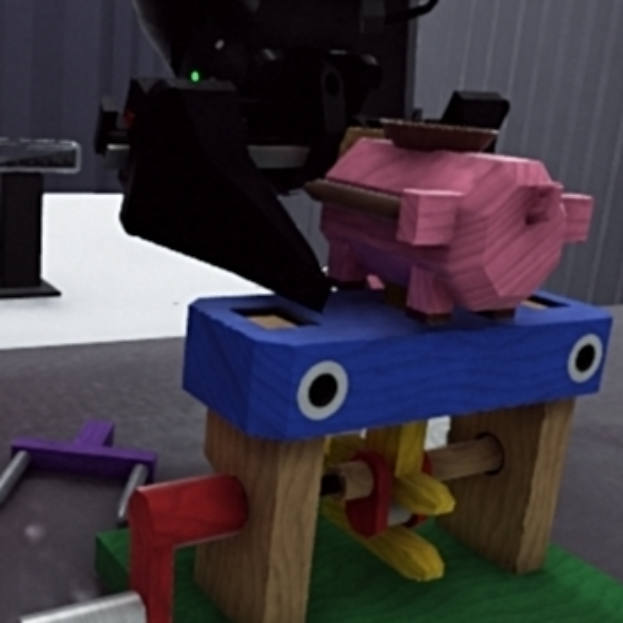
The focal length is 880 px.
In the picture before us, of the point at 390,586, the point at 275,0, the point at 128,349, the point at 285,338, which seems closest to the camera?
the point at 285,338

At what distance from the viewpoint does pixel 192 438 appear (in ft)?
1.536

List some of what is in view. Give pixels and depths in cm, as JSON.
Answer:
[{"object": "pig", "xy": [459, 232], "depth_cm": 25.0}, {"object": "crank", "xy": [119, 615], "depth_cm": 25.2}, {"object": "link", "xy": [91, 457], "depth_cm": 40.4}]

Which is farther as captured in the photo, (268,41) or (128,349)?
(128,349)

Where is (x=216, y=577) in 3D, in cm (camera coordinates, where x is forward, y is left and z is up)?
(28.8, 3.1, -8.8)

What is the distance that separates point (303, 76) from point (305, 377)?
14.5cm

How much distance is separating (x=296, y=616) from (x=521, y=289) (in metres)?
0.121

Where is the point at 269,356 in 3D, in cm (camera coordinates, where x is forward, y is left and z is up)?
(24.0, 1.1, -1.2)

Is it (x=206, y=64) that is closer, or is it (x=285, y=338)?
(x=285, y=338)

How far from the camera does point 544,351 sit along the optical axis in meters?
0.299

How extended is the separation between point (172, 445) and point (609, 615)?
22.9 centimetres

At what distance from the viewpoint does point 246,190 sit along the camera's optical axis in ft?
0.920

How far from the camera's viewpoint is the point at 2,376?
0.530m

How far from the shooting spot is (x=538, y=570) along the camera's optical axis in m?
0.339

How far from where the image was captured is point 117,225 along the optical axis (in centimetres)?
109.7

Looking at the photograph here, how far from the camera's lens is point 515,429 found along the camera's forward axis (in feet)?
1.079

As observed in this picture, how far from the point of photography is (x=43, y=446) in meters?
0.405

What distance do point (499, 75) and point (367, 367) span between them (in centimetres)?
144.1
